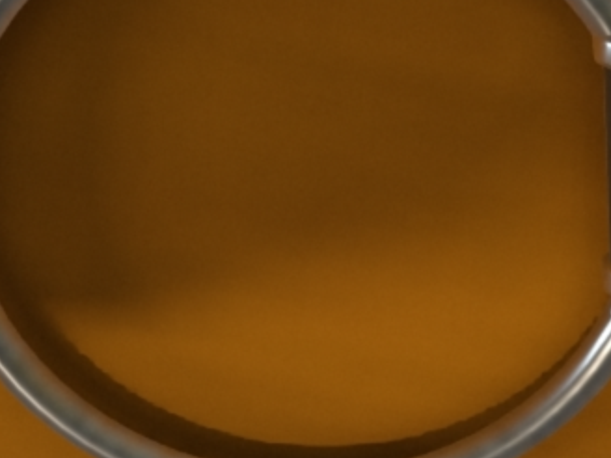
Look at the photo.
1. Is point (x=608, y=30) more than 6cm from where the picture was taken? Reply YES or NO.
YES
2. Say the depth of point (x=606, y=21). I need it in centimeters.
roughly 10.4cm
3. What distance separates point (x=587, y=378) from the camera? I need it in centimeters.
roughly 11.7cm
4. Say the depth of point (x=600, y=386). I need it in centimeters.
roughly 11.7cm
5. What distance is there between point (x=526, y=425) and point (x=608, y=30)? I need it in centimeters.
roughly 3.0cm
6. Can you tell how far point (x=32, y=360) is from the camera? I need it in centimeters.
roughly 11.8cm
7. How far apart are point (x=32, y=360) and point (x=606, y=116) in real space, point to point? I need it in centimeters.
roughly 4.3cm
